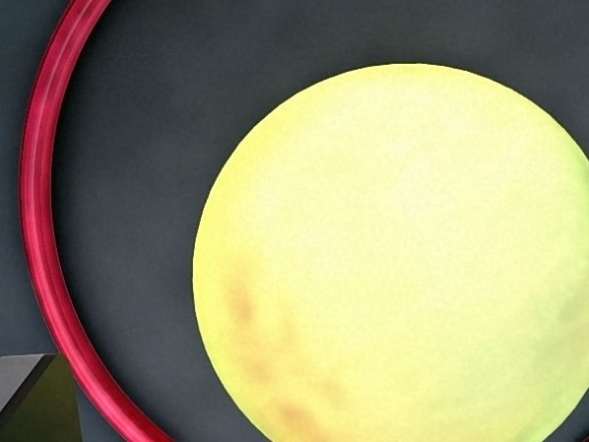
The side of the gripper that the red ring at <72, 337> is on is the left.
The gripper's remaining advance to be level with the red ring at <72, 337> is 6.7 cm.
To be level with the yellow ball at <399, 188>, the gripper must still advance 1.5 cm.
The arm's lateral step to align the jaws with the yellow ball at <399, 188> is 0.4 cm to the left.
